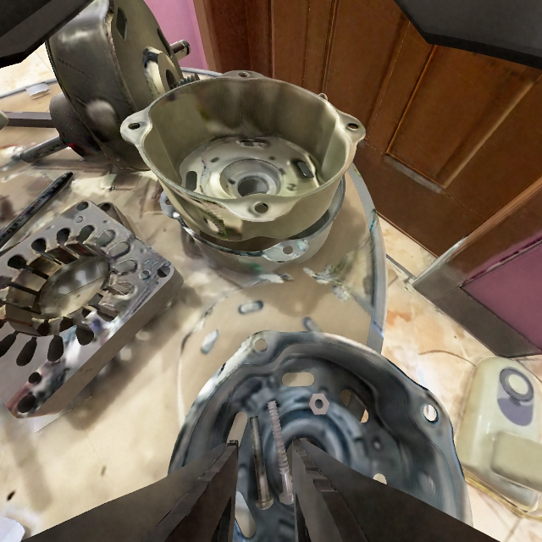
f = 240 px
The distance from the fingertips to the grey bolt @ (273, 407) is 0.9 inches.
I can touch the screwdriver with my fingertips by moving 5.7 inches left, 4.7 inches up and 3.0 inches forward.
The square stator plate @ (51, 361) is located 3.5 inches from the end effector's fingertips.
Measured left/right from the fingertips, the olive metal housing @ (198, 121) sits 1.4 inches left.
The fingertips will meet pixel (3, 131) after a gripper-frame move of 8.6 inches left, 7.2 inches up and 4.3 inches forward.
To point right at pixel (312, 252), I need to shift 1.0 inches right and 2.9 inches up.
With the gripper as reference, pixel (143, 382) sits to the left.
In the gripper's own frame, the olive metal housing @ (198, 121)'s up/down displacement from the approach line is 5.6 inches up.
